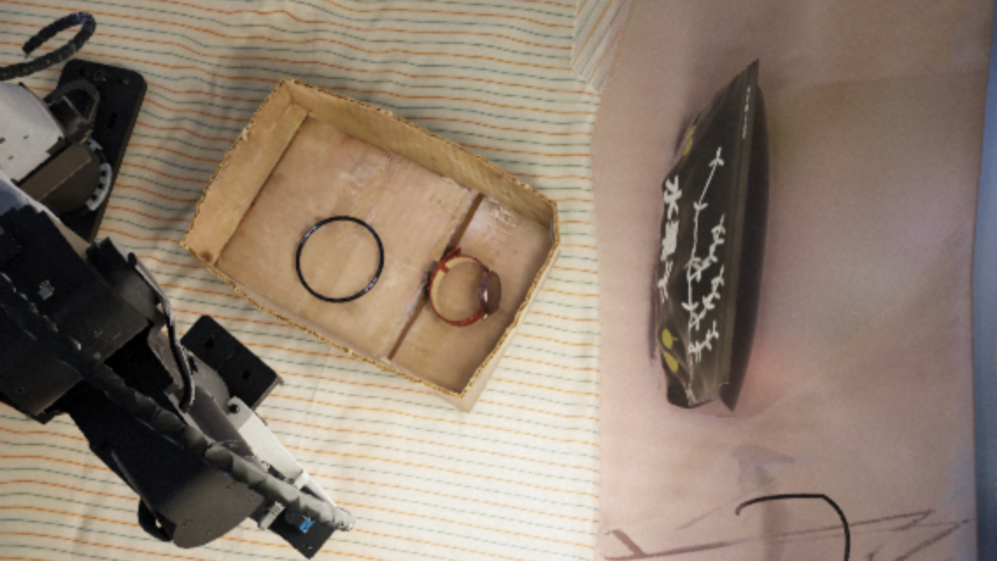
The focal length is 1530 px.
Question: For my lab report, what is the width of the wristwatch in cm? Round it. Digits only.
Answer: 6

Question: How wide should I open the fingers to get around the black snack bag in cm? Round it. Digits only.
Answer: 8

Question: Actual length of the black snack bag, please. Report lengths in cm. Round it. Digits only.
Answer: 24

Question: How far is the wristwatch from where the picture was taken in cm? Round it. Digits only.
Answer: 114

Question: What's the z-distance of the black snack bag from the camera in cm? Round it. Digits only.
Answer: 110

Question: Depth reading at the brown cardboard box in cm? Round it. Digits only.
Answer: 121

